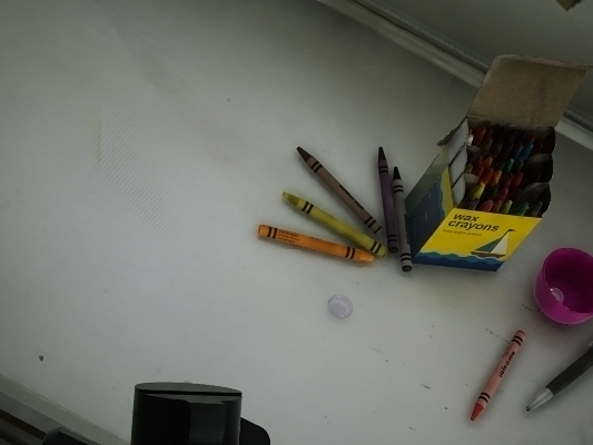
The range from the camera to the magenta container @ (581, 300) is 1.36m.
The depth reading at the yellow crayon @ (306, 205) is 1.31m.
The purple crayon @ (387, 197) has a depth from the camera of 1.34m.
